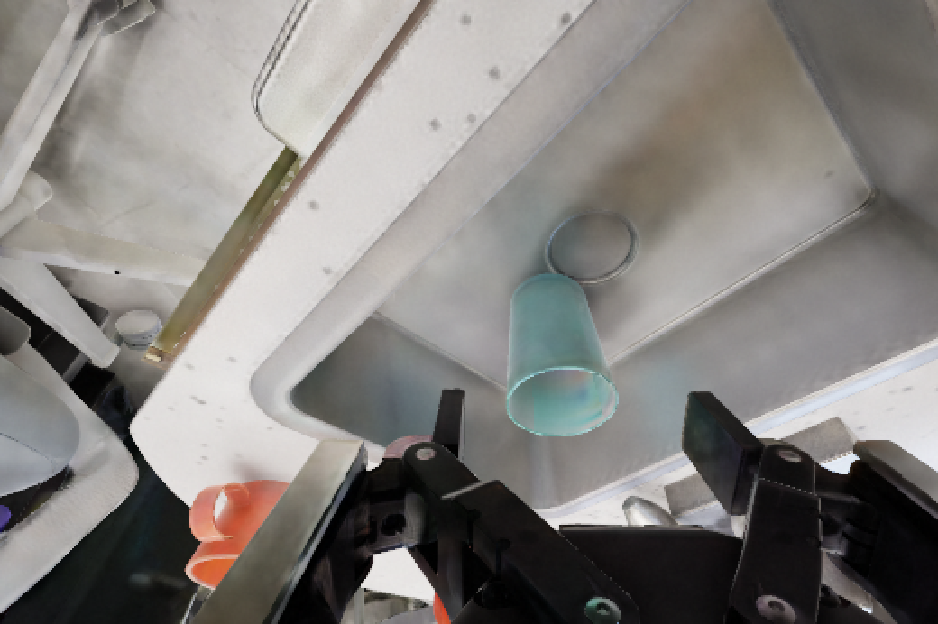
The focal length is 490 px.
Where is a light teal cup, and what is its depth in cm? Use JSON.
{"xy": [540, 394], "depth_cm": 23.5}
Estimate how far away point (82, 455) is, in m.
0.528
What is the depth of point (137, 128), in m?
0.662
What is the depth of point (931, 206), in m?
0.174
